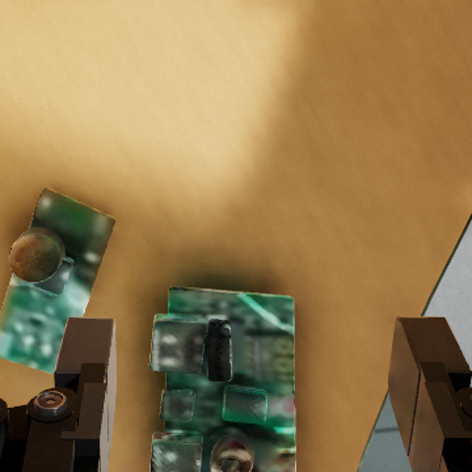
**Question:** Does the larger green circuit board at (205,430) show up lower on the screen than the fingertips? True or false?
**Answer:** True.

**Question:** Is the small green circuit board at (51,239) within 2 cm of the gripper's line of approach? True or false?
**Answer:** False.

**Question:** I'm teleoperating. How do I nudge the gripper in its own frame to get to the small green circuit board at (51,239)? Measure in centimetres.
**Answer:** Left: 4.5 cm / down: 1.1 cm / forward: 6.7 cm.

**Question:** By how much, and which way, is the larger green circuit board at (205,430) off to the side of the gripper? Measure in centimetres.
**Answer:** Left: 0.7 cm.

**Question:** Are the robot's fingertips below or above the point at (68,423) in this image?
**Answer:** Above.

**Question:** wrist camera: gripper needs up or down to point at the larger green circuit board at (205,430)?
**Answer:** Down.

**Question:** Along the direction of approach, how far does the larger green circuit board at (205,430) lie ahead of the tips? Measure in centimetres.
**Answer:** 5.7 cm.

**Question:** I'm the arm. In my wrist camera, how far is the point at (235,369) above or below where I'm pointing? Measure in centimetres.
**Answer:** Down: 4.5 cm.

